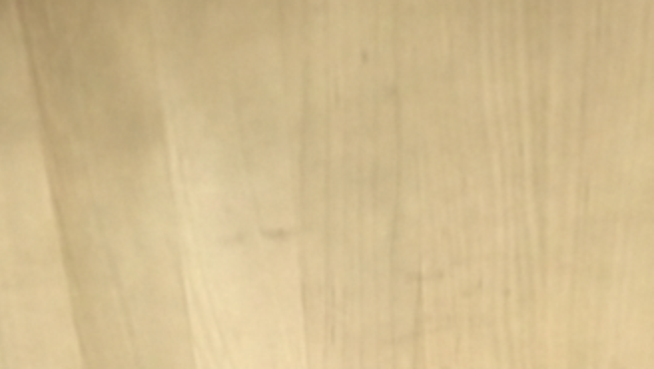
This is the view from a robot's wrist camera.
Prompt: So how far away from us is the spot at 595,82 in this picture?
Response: It's 181 mm away.

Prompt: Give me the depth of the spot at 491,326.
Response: It's about 203 mm away.

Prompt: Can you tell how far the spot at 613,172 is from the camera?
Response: Around 187 mm.

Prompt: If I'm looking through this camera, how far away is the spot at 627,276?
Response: Estimated at 195 mm.

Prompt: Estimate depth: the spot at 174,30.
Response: The depth is 187 mm.

